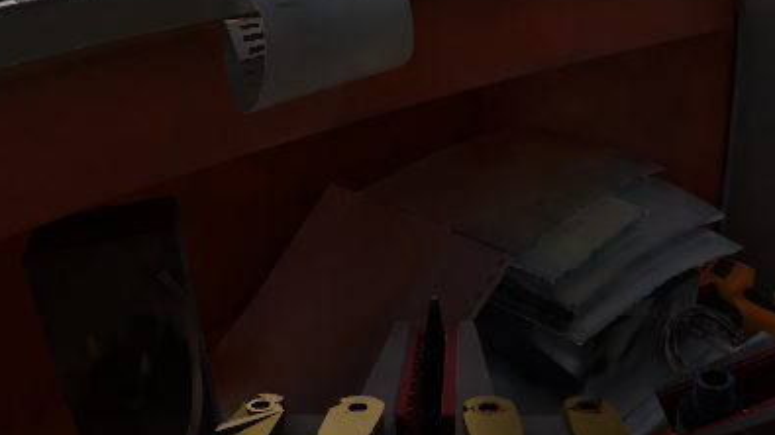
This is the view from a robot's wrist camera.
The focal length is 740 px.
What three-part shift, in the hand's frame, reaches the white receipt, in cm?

Left 3.2 cm, then up 10.4 cm, then forward 5.4 cm.

